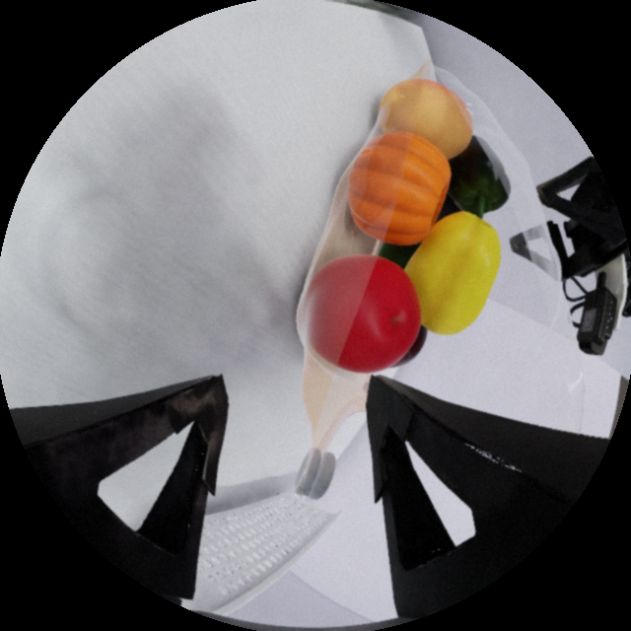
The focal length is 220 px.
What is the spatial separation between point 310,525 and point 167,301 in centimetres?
31.6

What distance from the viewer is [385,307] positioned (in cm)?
10.9

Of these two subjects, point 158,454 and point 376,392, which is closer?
point 376,392

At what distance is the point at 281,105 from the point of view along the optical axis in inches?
2.97

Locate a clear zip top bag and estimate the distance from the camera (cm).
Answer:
[537,386], 7.5 cm

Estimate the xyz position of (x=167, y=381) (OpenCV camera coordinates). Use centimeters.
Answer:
(-7.6, 3.4, 9.3)

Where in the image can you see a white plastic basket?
[254, 517]

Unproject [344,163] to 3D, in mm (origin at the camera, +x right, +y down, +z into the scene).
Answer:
(20, -105, 127)

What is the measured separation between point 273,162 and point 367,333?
0.10 meters

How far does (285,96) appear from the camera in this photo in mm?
73

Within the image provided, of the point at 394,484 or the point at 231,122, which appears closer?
the point at 394,484

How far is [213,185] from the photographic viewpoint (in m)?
0.08

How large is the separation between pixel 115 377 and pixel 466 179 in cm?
25.4

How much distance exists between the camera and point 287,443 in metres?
0.23

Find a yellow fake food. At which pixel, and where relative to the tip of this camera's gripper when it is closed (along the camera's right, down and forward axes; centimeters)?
(448,303), offset (9.4, -3.6, 5.4)

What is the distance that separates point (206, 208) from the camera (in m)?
0.08

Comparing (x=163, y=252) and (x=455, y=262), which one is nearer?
(x=163, y=252)

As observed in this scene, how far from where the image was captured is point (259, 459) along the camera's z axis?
197 mm

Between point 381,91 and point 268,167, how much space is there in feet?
0.48

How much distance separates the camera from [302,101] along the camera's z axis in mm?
81
